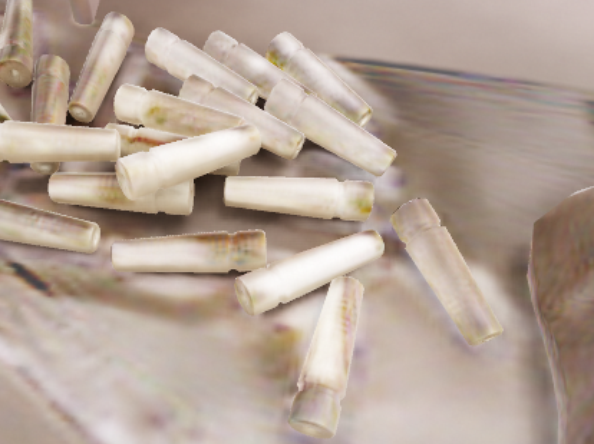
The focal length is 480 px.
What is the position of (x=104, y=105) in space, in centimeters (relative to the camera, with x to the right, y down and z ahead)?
(-4.2, -2.4, 10.3)

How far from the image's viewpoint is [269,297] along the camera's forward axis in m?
0.076

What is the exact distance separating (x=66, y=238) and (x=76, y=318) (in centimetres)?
1.4

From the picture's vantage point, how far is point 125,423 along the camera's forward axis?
6.6cm

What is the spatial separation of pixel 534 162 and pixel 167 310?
7.8 centimetres

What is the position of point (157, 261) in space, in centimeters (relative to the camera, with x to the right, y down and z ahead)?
(-2.4, 0.7, 7.7)

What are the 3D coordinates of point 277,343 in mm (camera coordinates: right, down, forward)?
(-4, 21, 78)

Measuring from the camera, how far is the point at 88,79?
0.319ft

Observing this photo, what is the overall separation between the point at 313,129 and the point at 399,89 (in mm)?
29

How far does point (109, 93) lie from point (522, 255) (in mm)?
87

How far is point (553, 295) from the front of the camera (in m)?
0.083

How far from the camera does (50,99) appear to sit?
0.092 metres

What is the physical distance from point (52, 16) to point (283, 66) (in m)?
0.057

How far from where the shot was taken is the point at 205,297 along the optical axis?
0.265 feet

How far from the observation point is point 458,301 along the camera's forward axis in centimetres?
8.3

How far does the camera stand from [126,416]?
0.066 metres

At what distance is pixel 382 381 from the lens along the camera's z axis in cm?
7.8
